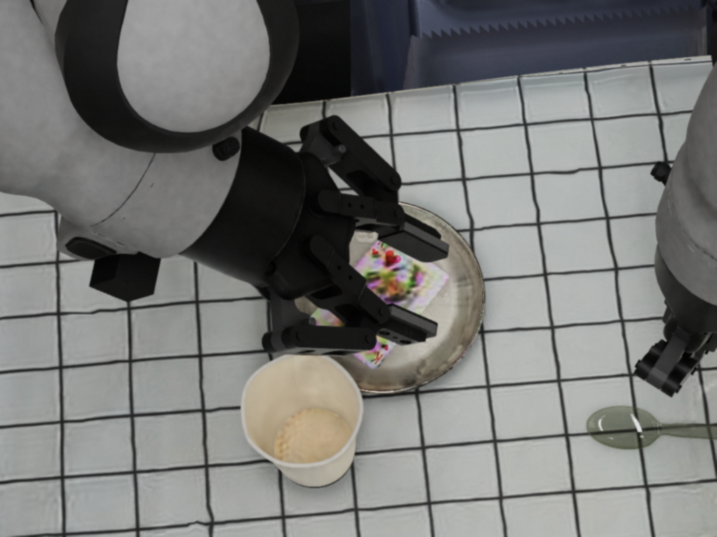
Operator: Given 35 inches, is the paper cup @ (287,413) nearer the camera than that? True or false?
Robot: false
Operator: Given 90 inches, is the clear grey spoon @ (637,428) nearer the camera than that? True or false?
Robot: true
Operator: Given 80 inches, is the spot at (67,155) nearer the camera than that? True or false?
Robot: true
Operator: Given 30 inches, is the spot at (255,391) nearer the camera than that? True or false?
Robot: false
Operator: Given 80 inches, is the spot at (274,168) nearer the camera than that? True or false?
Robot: true
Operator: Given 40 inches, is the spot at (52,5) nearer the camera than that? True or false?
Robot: true
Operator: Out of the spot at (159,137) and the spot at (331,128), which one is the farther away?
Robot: the spot at (331,128)
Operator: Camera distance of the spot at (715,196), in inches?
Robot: around 29.9 inches
